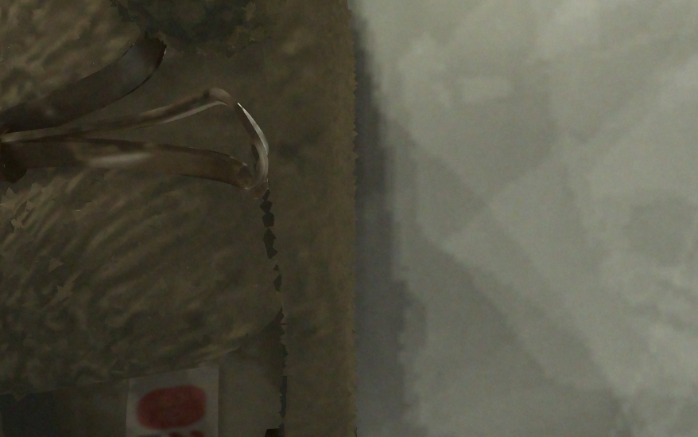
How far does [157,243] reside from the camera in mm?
94

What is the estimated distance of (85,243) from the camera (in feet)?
0.30

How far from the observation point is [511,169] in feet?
0.59

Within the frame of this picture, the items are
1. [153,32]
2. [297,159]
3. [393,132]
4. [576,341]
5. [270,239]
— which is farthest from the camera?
[576,341]

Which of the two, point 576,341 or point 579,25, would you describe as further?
point 576,341

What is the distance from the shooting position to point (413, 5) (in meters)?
0.17

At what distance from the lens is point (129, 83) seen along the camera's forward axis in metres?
0.10

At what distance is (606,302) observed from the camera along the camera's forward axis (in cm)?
19.2

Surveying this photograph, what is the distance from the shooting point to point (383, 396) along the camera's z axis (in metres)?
0.21

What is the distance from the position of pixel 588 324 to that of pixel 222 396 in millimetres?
116

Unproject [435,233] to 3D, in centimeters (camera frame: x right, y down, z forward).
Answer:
(2.6, 0.5, 18.7)

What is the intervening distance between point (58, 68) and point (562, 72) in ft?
0.42

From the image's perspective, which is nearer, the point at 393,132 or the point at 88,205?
the point at 88,205

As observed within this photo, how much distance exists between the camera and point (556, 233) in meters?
0.18

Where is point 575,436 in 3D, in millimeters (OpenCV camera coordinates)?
(77, 74, 210)

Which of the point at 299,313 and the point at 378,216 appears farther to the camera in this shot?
the point at 378,216

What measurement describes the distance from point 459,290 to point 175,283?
0.12 meters

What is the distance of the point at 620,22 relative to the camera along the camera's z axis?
16.4 cm

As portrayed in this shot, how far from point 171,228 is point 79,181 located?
0.052ft

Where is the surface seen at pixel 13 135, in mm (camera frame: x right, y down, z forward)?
(-49, -12, 90)

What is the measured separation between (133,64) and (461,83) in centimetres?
10.1

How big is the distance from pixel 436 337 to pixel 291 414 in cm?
8.7

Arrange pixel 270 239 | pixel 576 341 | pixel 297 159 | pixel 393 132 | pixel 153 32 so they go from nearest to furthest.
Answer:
1. pixel 153 32
2. pixel 297 159
3. pixel 270 239
4. pixel 393 132
5. pixel 576 341
